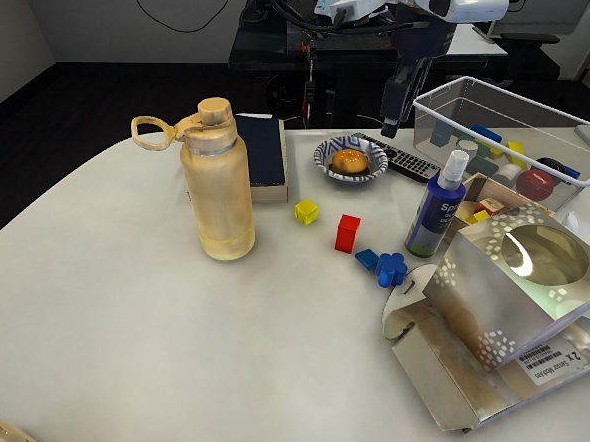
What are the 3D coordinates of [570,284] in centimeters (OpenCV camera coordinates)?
(25.4, 5.7, 34.1)

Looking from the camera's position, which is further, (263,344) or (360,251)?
(360,251)

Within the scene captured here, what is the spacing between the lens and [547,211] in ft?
1.893

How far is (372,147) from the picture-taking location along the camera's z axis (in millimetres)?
736

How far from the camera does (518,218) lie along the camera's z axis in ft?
1.287

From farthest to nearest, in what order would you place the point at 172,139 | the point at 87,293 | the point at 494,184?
the point at 494,184, the point at 87,293, the point at 172,139

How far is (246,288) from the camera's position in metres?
0.538

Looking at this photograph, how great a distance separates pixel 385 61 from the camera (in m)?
0.775

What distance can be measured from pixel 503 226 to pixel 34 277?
2.182ft

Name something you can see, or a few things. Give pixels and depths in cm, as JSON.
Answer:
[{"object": "beige water bottle", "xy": [232, 214], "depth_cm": 49.8}, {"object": "cardboard mailing box", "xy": [428, 345], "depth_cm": 43.1}, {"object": "red block", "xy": [347, 223], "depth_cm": 55.3}, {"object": "tissue box", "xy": [515, 282], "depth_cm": 34.1}]

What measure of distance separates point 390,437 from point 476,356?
13.4cm

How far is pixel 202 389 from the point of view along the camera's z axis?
44.0cm

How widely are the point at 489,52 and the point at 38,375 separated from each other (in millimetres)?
1043

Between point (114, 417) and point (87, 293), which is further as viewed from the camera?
point (87, 293)

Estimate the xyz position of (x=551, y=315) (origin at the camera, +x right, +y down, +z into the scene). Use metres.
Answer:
(0.221, 0.080, 0.320)

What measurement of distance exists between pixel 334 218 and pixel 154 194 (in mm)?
359

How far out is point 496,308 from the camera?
1.218 ft

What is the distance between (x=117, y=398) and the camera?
43.0 centimetres
